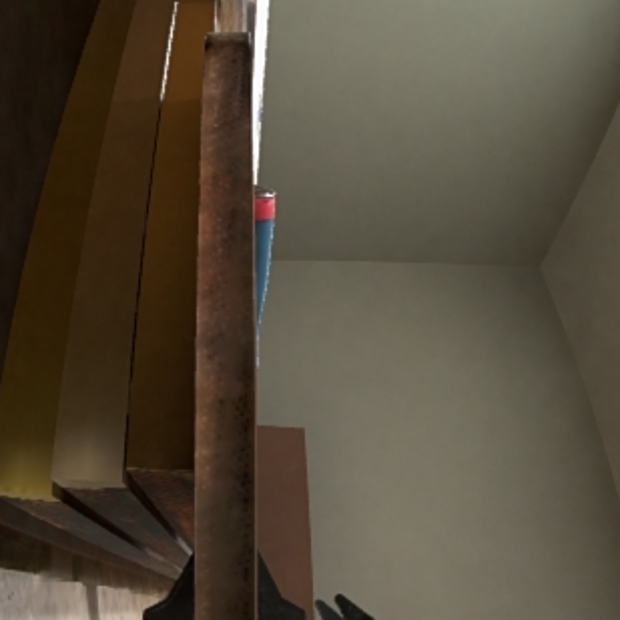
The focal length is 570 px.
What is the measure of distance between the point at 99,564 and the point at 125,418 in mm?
472

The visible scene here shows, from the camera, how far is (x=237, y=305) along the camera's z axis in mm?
134

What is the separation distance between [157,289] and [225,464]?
0.07 m

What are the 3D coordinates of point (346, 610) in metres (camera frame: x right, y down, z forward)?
(0.036, 0.247, 0.428)

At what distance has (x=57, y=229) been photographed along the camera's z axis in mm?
181

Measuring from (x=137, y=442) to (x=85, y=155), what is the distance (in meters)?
0.11

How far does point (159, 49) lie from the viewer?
9.17 inches

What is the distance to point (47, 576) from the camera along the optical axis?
14.27 inches

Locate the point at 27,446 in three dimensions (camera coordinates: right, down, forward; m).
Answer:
(-0.079, 0.039, 0.144)

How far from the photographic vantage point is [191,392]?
6.34 inches

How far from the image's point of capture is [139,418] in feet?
0.51

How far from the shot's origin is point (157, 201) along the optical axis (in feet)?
0.64

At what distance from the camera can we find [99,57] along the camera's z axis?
0.756ft

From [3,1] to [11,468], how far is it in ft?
0.96

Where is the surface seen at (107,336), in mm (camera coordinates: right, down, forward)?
(-60, 8, 162)

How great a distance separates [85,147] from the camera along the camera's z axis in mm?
201

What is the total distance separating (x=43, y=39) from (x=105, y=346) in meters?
0.32
